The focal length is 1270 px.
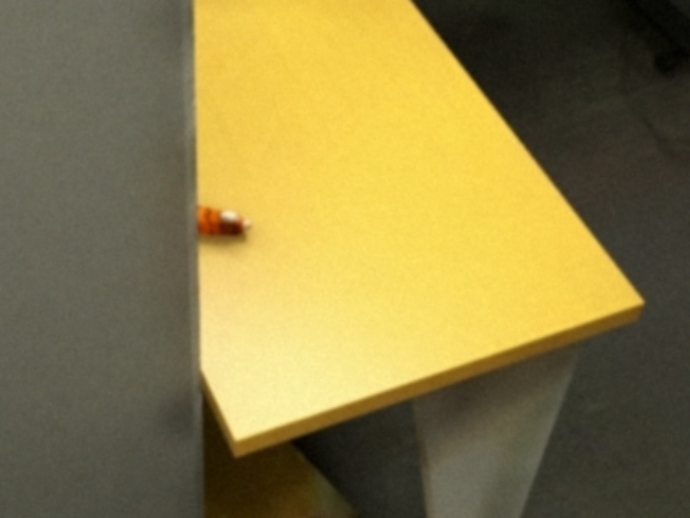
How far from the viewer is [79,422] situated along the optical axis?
1130mm

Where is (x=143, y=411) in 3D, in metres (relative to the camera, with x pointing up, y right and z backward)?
(-0.141, -0.186, -1.161)

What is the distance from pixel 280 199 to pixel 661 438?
39.91 inches

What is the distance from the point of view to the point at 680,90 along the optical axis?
8.885 feet

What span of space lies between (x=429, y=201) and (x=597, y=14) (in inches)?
63.54

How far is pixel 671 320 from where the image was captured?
2288 mm

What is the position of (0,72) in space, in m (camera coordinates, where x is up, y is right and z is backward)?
(0.120, -0.223, -0.816)

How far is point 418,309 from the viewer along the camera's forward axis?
50.73 inches

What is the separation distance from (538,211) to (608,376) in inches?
34.47

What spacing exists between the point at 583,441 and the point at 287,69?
0.91 meters

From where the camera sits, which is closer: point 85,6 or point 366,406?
point 85,6

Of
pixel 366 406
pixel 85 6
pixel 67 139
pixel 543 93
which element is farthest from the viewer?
pixel 543 93

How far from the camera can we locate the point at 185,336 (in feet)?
3.63

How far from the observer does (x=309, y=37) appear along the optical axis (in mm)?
1562

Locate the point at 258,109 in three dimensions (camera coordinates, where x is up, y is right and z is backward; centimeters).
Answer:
(17.2, -10.0, -147.0)

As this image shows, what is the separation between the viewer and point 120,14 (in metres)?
0.83

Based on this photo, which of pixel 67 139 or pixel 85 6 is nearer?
pixel 85 6

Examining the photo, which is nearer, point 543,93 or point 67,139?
point 67,139

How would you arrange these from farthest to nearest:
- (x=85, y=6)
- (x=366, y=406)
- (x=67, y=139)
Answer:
(x=366, y=406) > (x=67, y=139) > (x=85, y=6)

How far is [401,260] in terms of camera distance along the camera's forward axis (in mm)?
1331

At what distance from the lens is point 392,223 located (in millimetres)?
1365

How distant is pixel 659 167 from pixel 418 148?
122.7 cm

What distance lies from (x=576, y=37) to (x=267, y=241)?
1.65 metres
